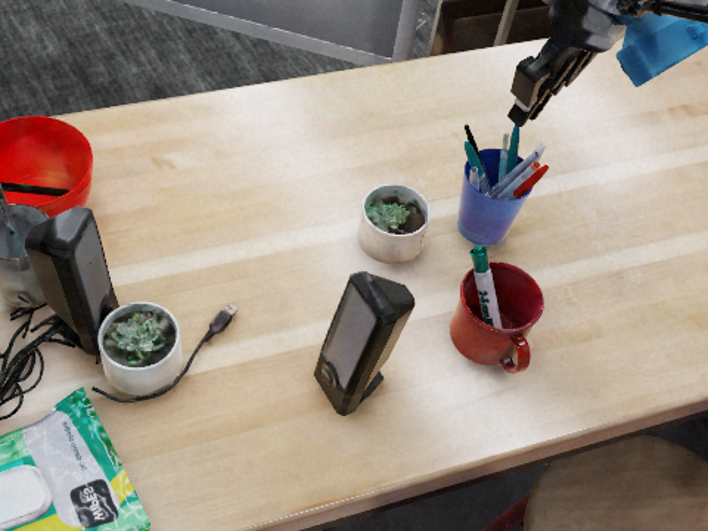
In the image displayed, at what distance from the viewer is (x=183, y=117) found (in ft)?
3.74

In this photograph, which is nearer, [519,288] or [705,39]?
[705,39]

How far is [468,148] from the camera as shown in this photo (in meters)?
0.99

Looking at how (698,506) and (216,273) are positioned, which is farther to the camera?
(698,506)

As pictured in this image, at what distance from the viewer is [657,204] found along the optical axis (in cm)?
114.1

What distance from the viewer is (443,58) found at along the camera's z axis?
4.153 ft

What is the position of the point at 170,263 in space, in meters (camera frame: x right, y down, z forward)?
(-0.209, -0.003, 1.000)

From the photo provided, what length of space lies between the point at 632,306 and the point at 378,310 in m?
0.39

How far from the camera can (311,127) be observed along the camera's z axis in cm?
115.4

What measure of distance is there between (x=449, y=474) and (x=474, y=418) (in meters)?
0.07

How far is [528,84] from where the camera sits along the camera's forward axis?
89.4cm

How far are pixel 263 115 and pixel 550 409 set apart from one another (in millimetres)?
524

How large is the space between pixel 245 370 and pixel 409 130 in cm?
42.1

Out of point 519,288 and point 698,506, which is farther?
point 698,506

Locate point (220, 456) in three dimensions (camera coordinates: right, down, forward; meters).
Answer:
(-0.132, 0.188, 0.868)

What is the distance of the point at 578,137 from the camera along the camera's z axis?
1198mm

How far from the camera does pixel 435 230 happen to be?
1.07 metres
